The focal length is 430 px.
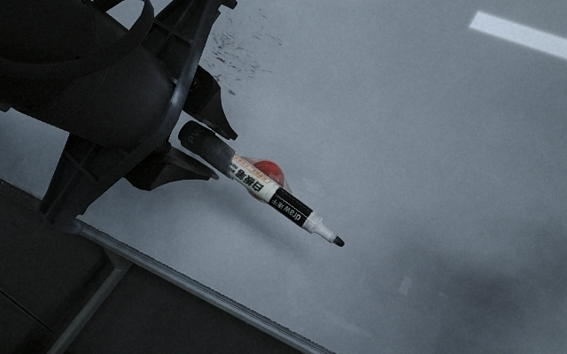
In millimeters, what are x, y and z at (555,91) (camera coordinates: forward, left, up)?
(298, -190, 60)

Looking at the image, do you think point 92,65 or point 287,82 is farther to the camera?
point 287,82

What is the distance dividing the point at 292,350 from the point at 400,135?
0.870 m

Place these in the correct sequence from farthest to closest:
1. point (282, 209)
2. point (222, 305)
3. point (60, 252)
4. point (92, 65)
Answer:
point (60, 252)
point (222, 305)
point (282, 209)
point (92, 65)

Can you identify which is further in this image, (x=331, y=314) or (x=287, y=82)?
(x=331, y=314)

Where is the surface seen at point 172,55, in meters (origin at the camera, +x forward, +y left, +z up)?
(0.232, 0.060, 0.066)

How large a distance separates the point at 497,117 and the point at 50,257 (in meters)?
1.218

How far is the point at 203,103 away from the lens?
0.237 m

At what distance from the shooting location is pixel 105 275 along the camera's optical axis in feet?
3.820

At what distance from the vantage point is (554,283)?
13.15 inches

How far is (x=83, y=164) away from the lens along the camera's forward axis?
23.1 cm

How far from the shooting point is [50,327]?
1072 mm

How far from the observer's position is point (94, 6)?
203 millimetres

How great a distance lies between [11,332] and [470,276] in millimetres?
1130

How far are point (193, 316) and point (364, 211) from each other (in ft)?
2.838

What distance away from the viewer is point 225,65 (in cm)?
38.1

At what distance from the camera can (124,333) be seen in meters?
1.074
